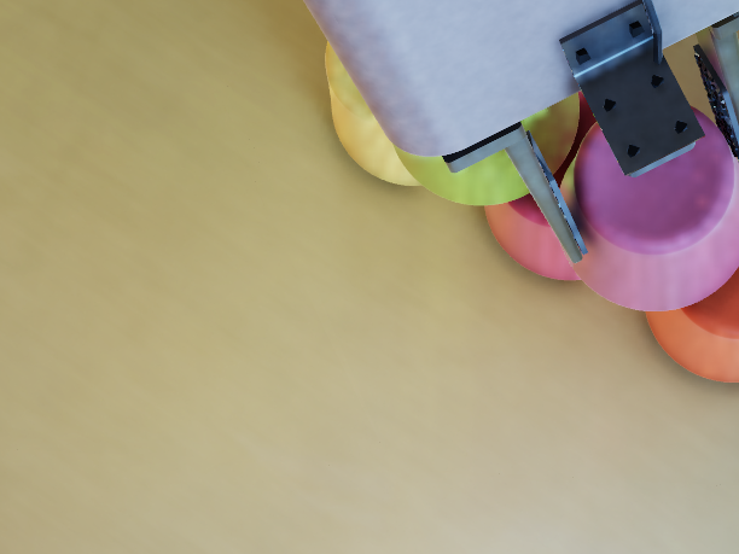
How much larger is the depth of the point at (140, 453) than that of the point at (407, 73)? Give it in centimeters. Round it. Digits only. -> 28
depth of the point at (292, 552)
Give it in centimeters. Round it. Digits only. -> 84
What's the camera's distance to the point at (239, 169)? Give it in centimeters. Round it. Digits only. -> 87
